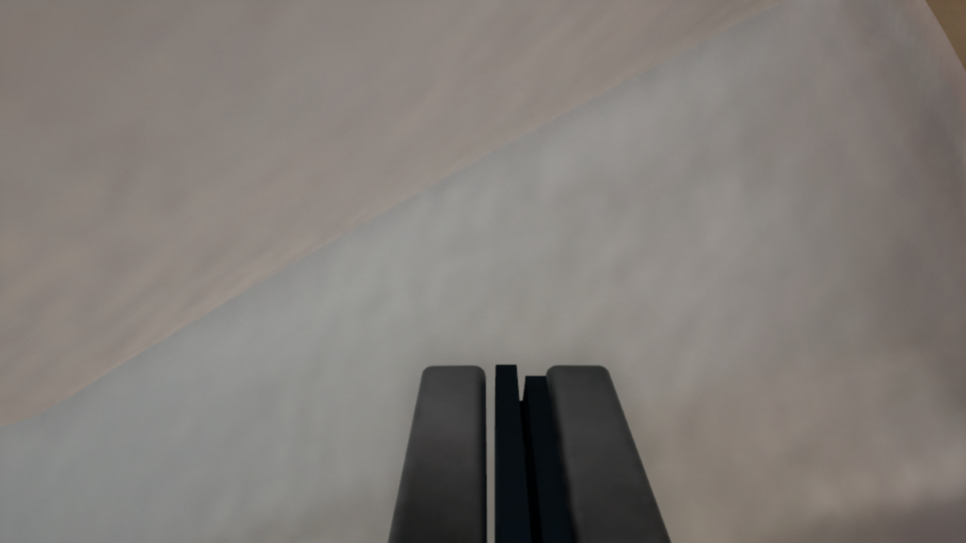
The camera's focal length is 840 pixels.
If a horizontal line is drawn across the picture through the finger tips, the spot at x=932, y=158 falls above it.
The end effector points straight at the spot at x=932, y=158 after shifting 4.6 cm right and 2.6 cm up.
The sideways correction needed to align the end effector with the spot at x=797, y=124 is 3.2 cm right.
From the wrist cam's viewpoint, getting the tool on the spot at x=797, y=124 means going up.
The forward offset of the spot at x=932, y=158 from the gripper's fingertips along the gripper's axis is 1.8 cm.
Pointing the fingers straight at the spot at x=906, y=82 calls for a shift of 4.4 cm right and 3.4 cm up.
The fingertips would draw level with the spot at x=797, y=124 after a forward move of 2.2 cm.
